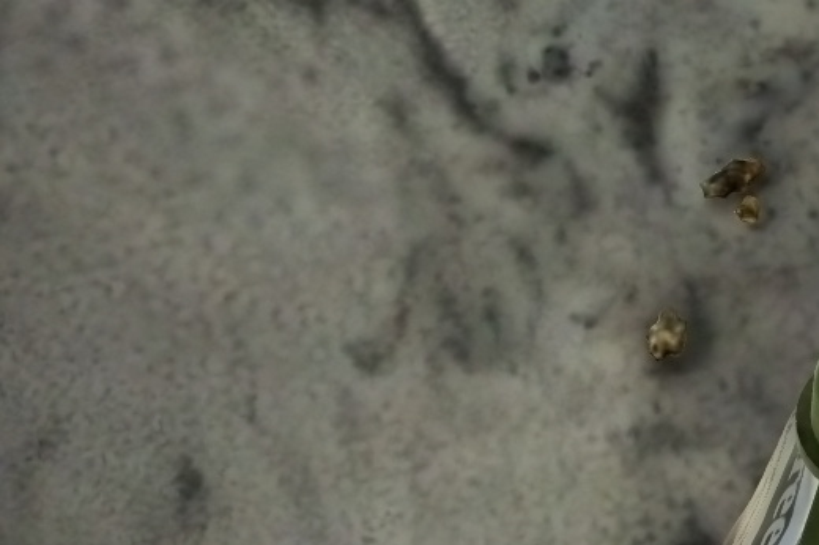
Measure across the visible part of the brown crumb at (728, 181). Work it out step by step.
Actual size ≈ 1.1 cm
Edge pixels: (706, 198), (759, 160)
Size in the image = √((759 - 706)² + (198 - 160)²) = 65 px
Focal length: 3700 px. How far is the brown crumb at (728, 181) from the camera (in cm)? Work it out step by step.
Depth = focal length × actual size / size in the image = 3700 × 1.1 / 65 = 62.6 cm
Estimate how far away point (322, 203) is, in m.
0.640
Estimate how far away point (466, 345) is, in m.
0.633
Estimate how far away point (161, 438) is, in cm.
62.6
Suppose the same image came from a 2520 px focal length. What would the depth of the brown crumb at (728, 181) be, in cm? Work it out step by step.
Depth = focal length × actual size / size in the image = 2520 × 1.1 / 65 = 42.6 cm
